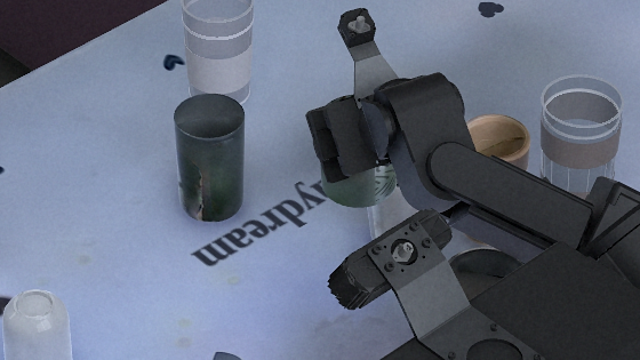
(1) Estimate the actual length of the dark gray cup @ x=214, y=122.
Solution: That's around 0.13 m.
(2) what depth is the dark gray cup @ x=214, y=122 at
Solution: Its depth is about 2.98 m.
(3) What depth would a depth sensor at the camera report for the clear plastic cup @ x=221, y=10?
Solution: 3.11 m from the camera.
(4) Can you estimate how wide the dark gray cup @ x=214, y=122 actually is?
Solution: Looks like 0.07 m.
